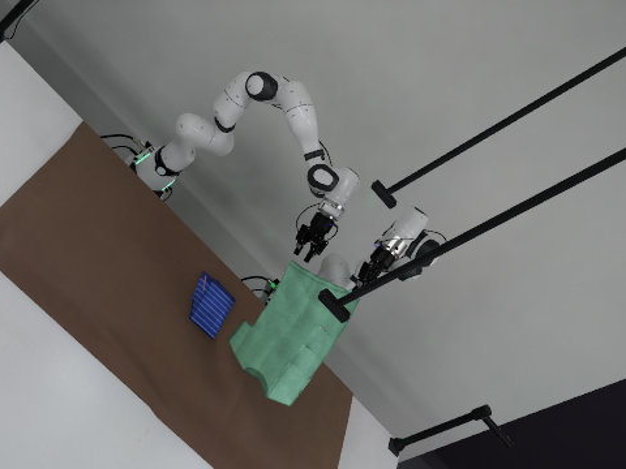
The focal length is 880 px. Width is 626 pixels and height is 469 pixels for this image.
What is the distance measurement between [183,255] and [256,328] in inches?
16.61

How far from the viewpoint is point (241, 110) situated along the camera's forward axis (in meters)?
3.232

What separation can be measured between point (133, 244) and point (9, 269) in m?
0.538

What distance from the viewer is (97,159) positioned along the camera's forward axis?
316.4 centimetres

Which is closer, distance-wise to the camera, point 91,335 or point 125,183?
point 91,335

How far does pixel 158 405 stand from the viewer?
9.398 ft

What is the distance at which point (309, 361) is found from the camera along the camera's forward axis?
9.605 feet

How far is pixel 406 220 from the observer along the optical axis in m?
2.877

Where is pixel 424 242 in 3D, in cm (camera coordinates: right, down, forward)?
(37.2, 2.8, 293.4)

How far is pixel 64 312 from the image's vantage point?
2.746 m

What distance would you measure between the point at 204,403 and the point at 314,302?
0.528 metres

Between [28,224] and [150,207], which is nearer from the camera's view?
[28,224]

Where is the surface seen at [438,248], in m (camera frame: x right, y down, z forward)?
(0.293, 0.032, 2.047)

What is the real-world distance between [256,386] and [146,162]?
3.181 ft

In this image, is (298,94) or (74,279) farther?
(298,94)

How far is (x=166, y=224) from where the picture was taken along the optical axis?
10.786 feet

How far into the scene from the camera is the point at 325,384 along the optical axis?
358.0 cm
